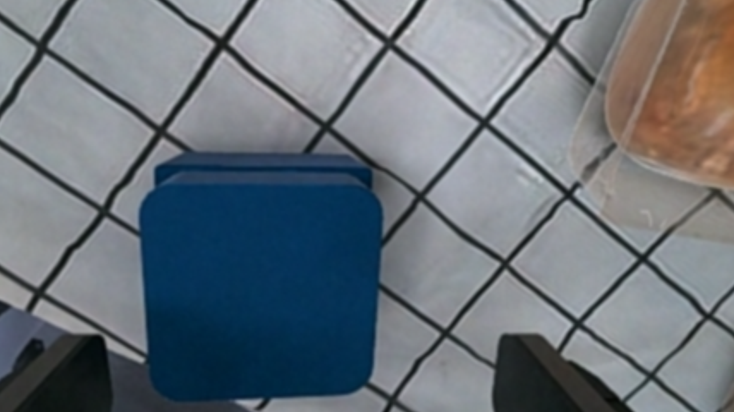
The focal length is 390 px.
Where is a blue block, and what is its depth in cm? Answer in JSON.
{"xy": [266, 241], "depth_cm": 9.9}
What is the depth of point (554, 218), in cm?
16.4
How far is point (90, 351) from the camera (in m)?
0.079
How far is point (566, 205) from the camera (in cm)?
16.3
